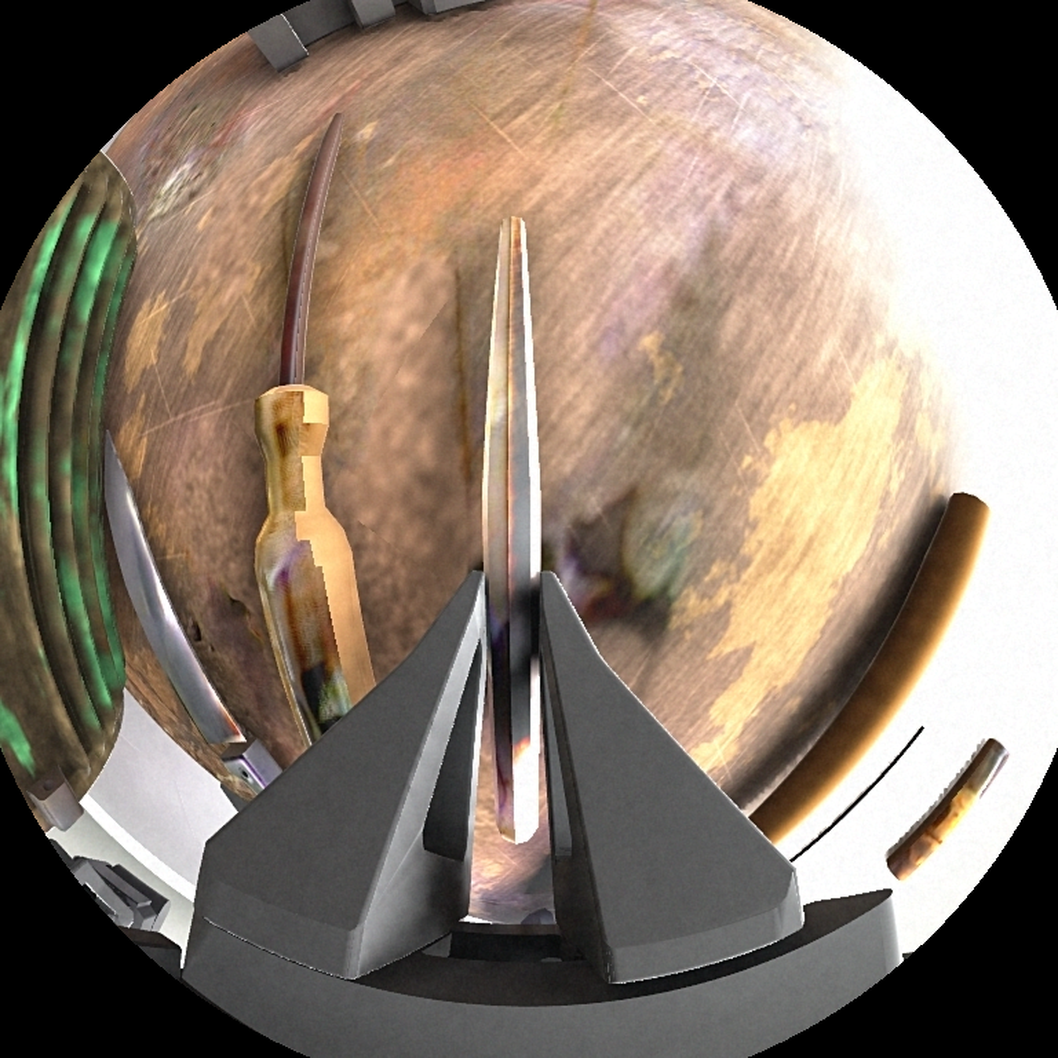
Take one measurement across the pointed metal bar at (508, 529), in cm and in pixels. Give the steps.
Actual span ≈ 1.3 cm
Edges: (482, 529), (539, 529)
Span in pixels = 539 − 482 = 57 px
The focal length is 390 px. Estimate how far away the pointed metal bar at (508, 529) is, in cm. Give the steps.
Distance from the camera = focal length × actual span ÷ span in pixels = 390 × 1.3 ÷ 57 = 8.9 cm
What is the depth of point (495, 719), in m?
0.090
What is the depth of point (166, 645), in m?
0.108
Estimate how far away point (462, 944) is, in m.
0.041
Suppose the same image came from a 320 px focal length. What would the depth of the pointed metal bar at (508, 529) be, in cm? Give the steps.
Distance from the camera = focal length × actual span ÷ span in pixels = 320 × 1.3 ÷ 57 = 7.3 cm
